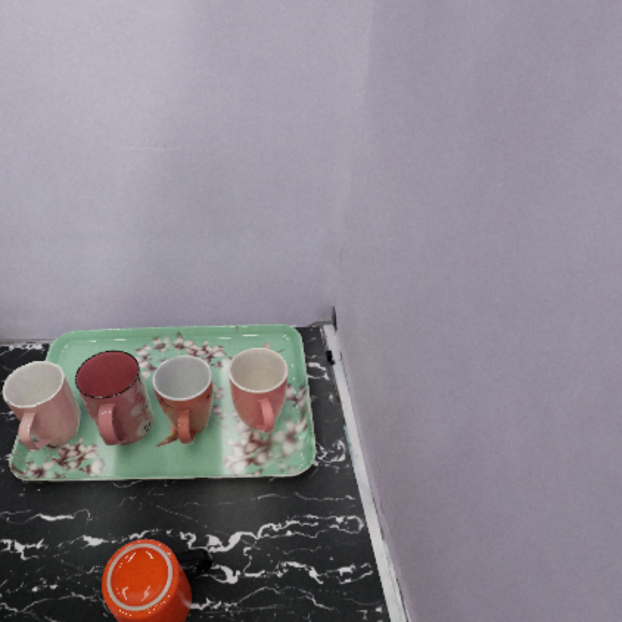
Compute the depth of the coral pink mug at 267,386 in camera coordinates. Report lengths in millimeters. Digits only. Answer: 707
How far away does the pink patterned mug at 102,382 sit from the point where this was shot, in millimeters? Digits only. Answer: 647
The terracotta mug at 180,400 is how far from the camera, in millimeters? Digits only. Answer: 587
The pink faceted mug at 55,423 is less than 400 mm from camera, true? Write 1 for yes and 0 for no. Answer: 0
